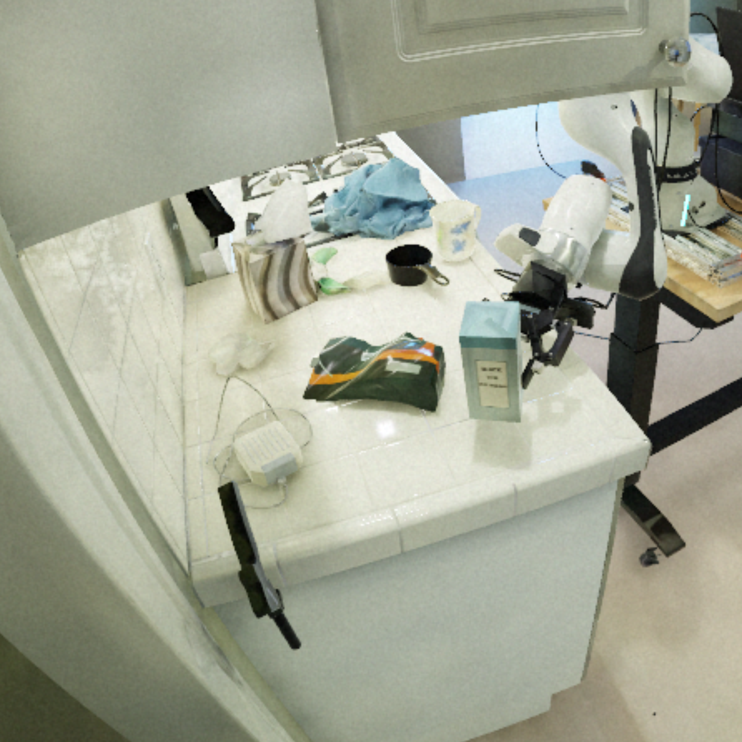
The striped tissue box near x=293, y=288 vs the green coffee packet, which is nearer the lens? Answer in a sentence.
The green coffee packet is closer.
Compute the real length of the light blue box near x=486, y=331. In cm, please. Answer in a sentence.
It's about 15.4 centimeters long.
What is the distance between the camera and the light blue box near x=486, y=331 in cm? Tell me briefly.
Roughly 75.3 centimeters from the viewpoint.
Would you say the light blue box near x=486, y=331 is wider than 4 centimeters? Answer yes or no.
yes
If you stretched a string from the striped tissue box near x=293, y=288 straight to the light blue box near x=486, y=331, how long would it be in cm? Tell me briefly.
Approximately 52.1 centimeters.
